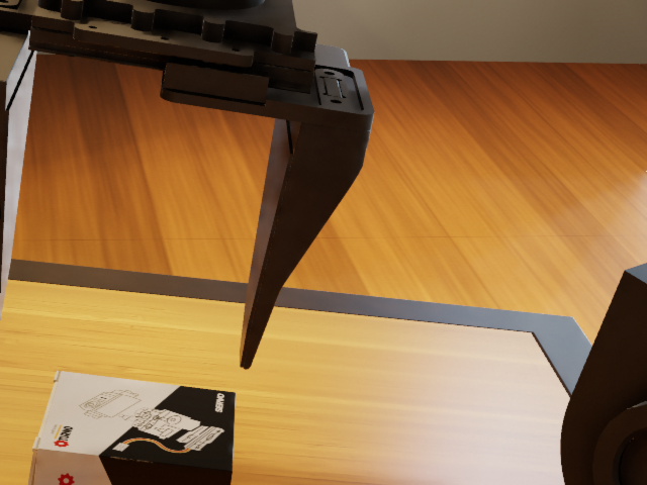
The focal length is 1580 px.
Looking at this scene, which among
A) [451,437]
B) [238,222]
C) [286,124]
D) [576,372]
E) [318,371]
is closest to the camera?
[286,124]

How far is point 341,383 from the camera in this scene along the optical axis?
64.9 centimetres

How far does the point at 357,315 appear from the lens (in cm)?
72.6

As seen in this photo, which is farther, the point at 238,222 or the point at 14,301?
the point at 238,222

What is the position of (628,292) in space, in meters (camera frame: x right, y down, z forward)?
(0.069, 0.011, 0.356)

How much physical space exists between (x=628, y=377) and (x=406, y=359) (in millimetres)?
328

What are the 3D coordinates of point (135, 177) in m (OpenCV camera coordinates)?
(-0.290, -0.101, 2.446)

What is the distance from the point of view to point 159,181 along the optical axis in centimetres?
243.7

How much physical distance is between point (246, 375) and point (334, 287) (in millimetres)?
1469

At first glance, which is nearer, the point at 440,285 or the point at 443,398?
the point at 443,398

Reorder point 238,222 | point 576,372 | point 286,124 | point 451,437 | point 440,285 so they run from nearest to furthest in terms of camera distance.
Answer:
1. point 286,124
2. point 451,437
3. point 576,372
4. point 440,285
5. point 238,222

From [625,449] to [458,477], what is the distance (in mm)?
232

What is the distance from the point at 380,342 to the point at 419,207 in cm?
172.1

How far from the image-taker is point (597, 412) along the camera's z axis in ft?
1.20

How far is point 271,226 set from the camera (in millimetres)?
459

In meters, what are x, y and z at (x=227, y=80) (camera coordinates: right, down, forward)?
(-0.027, -0.045, 0.441)

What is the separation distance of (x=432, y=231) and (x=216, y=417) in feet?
5.99

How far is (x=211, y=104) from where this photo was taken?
0.44 meters

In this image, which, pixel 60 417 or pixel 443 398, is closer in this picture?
pixel 60 417

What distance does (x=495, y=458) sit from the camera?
604 mm

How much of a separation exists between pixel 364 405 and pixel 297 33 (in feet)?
0.72

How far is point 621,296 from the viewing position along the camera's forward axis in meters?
0.36

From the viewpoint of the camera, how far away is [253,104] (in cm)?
44.3
